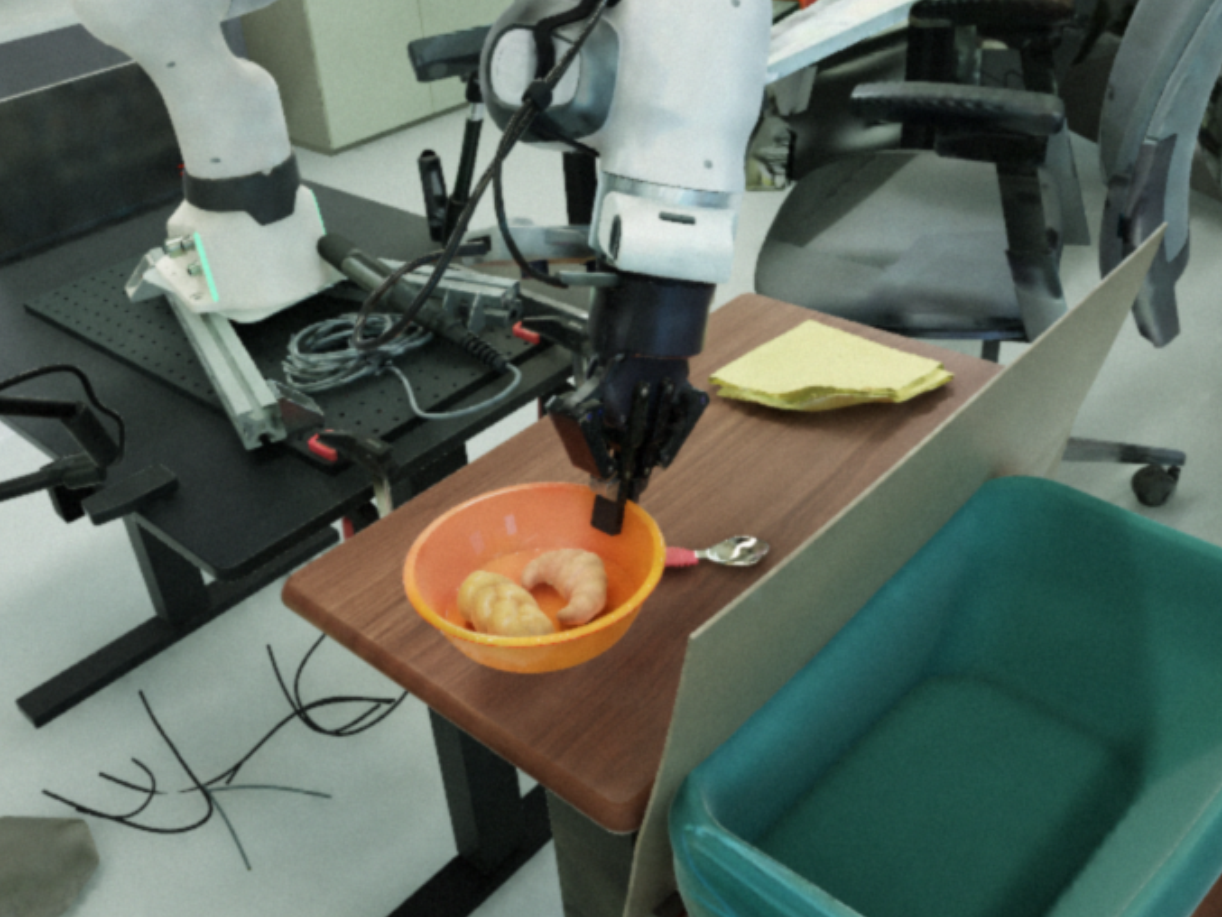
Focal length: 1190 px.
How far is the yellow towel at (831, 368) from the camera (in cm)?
102.1
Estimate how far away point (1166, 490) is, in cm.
204.8
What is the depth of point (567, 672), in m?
0.782
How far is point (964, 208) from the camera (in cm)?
187.8
